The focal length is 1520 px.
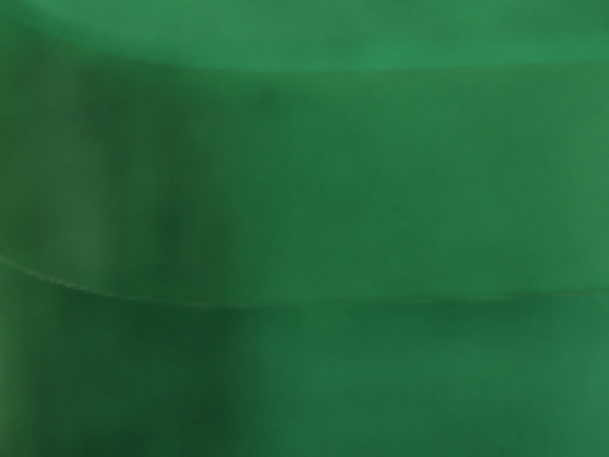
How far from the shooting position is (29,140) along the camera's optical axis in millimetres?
100

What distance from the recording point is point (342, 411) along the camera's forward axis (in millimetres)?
104

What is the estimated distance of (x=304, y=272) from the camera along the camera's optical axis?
9.8 cm

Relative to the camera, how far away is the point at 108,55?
0.313 ft

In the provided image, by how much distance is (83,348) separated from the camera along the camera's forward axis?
0.105 m

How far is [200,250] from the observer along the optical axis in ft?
0.321

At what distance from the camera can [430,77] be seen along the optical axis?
0.313 ft

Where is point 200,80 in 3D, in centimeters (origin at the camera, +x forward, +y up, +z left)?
(9.4, 0.9, 0.6)

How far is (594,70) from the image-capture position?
0.097 metres

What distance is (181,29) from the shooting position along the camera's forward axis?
9.7cm
